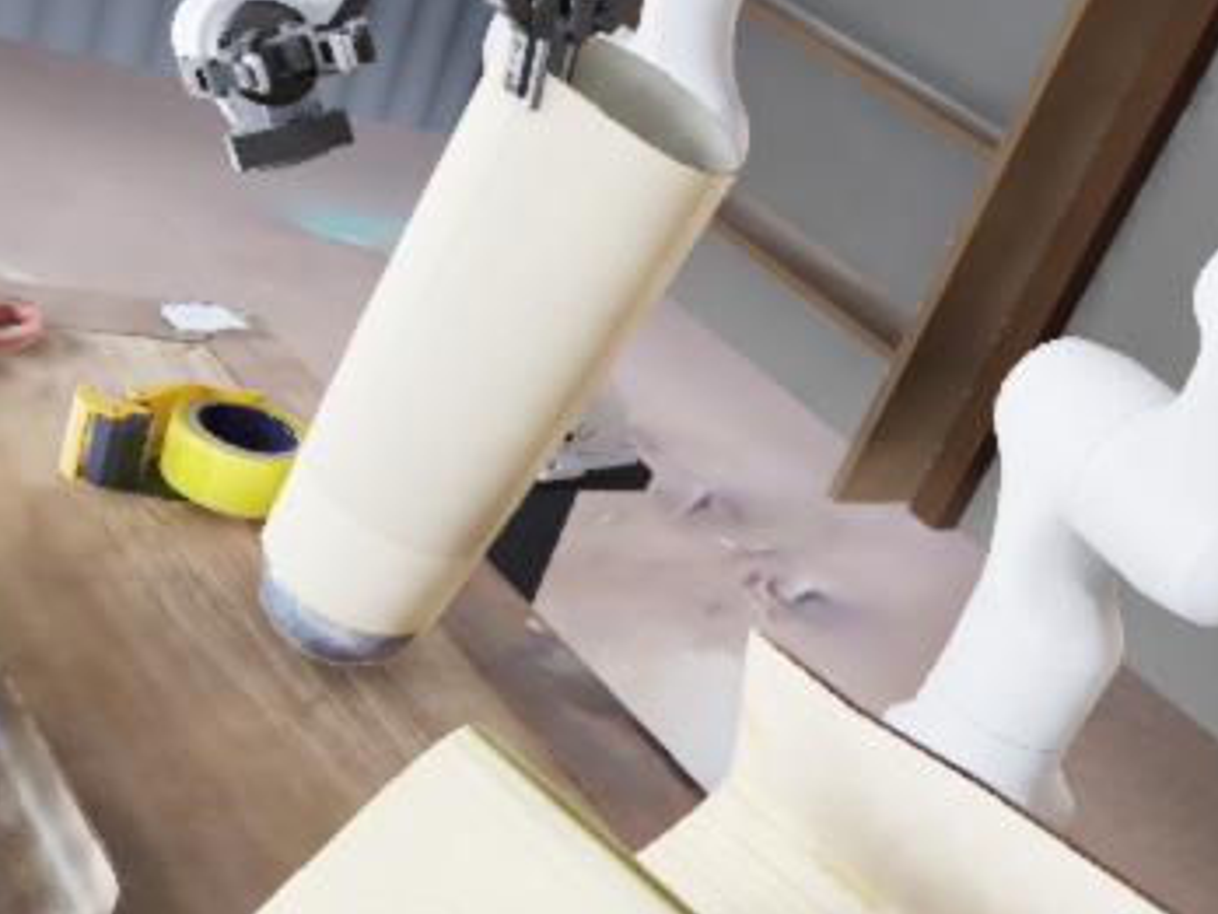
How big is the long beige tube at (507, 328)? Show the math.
Physical size ≈ 43.9 cm
Endpoints: (340, 665), (643, 58)
Size in pixels = √((643 - 340)² + (665 - 58)²) = 678 px
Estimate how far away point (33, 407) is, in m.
1.130
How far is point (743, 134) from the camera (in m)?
1.243
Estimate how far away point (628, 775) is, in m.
1.062
